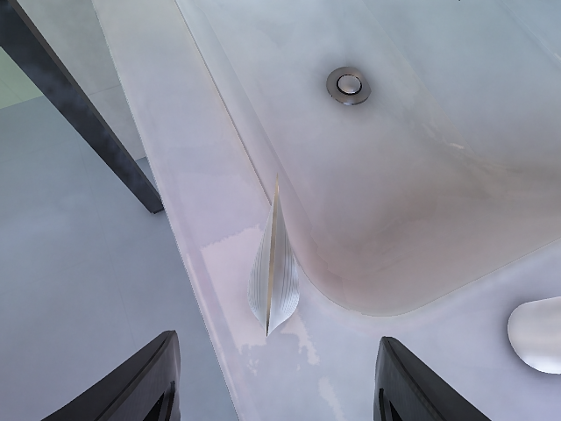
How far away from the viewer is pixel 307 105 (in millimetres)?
441

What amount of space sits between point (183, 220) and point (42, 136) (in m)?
1.111

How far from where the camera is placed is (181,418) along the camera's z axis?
0.823 m

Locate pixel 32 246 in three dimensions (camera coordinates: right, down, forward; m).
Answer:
(-0.682, 0.098, 0.969)

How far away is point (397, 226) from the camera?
36.9 cm

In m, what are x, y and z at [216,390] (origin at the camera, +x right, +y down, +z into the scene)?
(-0.155, 0.433, 0.846)

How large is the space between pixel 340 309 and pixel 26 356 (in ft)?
3.172

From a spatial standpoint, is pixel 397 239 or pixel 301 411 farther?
pixel 397 239

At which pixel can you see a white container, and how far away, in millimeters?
(271,255), 109 millimeters

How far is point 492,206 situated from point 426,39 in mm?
215

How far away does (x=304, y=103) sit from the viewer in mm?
442

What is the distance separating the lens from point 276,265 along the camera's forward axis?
11.7 cm

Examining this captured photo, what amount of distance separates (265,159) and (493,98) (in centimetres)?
25.1

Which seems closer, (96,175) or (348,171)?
(348,171)

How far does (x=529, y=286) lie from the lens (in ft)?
0.771

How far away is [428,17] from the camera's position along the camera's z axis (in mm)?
414

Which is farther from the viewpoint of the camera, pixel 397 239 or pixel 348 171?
pixel 348 171

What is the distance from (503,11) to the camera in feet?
1.109
